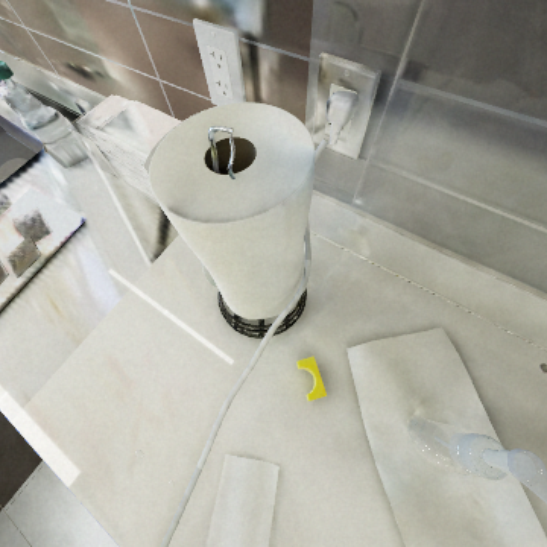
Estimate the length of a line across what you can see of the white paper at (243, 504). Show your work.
Physical span ≈ 8.4 cm
Edges: (215, 500), (273, 510)
Span in pixels = sqrt((273 - 215)^2 + (510 - 500)^2) = 59 px
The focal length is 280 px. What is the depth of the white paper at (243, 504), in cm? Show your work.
Depth = focal length * physical span / span in pixels = 280 * 8.4 / 59 = 39.9 cm
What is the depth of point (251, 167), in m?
0.24
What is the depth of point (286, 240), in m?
0.28
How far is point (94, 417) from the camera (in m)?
0.47
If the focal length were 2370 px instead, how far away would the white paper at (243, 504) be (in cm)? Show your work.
Depth = focal length * physical span / span in pixels = 2370 * 8.4 / 59 = 337.4 cm
